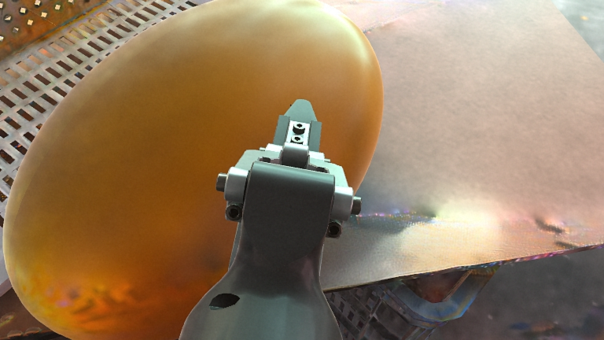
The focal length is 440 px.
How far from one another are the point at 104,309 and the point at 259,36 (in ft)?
0.673

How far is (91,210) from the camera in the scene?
0.860ft

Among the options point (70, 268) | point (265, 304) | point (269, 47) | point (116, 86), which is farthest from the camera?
point (269, 47)

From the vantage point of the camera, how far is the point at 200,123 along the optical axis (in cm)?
27.5

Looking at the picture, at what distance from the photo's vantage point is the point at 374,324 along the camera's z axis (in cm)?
52.2

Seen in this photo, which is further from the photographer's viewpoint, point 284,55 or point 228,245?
point 284,55

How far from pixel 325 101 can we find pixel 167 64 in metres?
0.109

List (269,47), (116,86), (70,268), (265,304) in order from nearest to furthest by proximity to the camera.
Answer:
(265,304)
(70,268)
(116,86)
(269,47)

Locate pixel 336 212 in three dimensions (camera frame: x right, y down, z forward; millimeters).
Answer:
(10, 12, 126)

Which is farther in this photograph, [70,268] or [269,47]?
[269,47]

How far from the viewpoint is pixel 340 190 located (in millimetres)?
127

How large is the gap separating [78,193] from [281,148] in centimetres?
15.8

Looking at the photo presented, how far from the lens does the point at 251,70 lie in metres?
0.296

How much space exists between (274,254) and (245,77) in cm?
19.2

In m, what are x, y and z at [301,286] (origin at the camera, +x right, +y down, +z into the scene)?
(0.000, 0.032, 0.123)

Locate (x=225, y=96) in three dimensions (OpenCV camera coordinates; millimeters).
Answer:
(-49, -47, 284)

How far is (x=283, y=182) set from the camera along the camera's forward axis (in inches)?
4.81

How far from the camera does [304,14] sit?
0.345 m

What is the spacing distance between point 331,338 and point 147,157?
0.185 meters

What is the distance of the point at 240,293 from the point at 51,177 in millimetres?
206

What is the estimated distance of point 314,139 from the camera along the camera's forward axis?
19.6cm

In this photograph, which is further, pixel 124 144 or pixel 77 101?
pixel 77 101

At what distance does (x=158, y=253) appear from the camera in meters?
0.268
